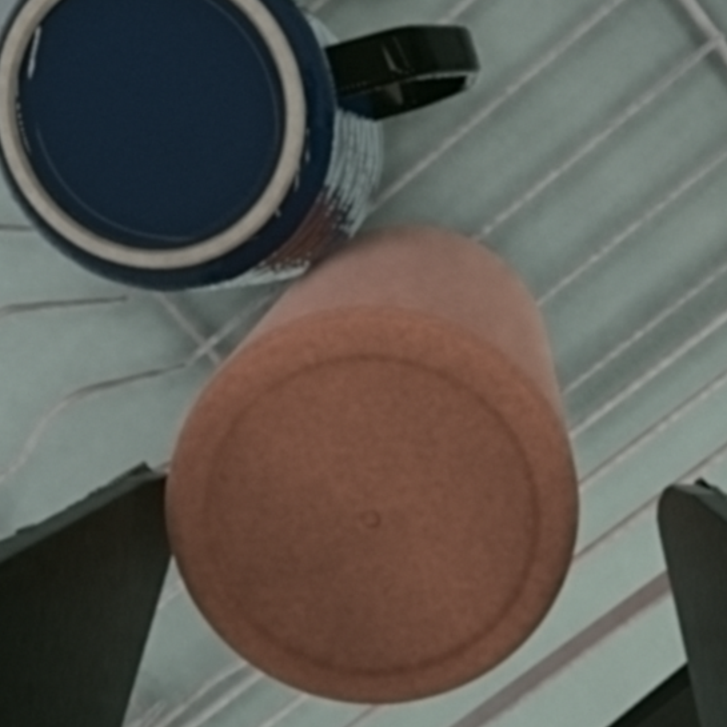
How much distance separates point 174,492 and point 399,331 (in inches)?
1.70

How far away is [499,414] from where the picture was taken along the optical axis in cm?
12.1

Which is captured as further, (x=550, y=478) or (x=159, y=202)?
(x=159, y=202)

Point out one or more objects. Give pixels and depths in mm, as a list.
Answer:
- dark blue mug (252, 130): 187 mm
- orange cup (411, 548): 127 mm

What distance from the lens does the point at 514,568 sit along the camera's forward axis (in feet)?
0.414

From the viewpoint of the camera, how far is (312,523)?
0.128 m

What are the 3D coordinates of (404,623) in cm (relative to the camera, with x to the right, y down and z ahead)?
(0.7, 4.1, 13.0)

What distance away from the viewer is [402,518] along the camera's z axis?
126 millimetres

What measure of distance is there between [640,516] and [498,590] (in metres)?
0.107

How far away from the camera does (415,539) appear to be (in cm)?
12.7

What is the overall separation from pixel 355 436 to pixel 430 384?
14mm

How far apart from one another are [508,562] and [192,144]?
120 millimetres

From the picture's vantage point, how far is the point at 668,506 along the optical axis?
0.138 m

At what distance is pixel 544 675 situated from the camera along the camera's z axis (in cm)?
19.4

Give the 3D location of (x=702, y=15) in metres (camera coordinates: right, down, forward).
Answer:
(0.109, -0.112, 0.253)

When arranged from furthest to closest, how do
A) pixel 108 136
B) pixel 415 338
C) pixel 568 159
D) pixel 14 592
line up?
pixel 568 159
pixel 108 136
pixel 415 338
pixel 14 592

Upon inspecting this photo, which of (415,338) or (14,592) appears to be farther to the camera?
(415,338)

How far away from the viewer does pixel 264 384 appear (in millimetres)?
124
